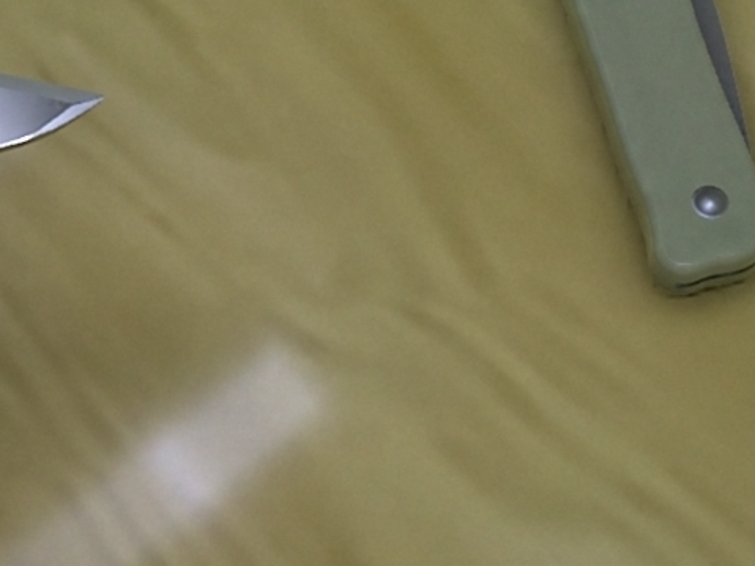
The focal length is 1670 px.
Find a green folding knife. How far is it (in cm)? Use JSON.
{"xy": [673, 164], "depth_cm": 27.6}
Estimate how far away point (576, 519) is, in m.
0.26
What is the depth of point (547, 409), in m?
0.27
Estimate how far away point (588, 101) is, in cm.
29.6
